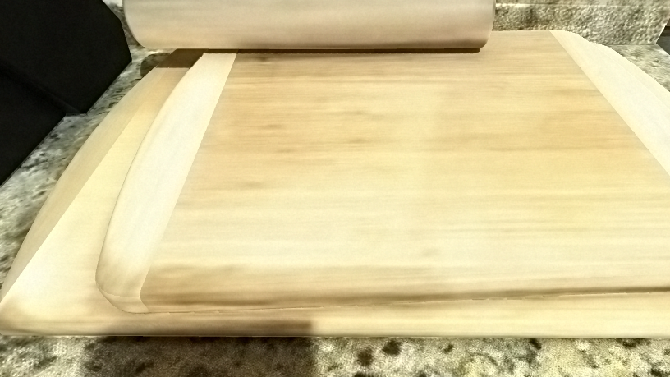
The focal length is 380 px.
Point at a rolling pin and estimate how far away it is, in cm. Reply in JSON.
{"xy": [456, 7], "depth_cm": 29.3}
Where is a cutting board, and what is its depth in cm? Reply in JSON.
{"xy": [398, 133], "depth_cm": 25.0}
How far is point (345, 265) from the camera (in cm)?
18.0
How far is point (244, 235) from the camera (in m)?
0.193
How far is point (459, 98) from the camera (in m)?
0.278
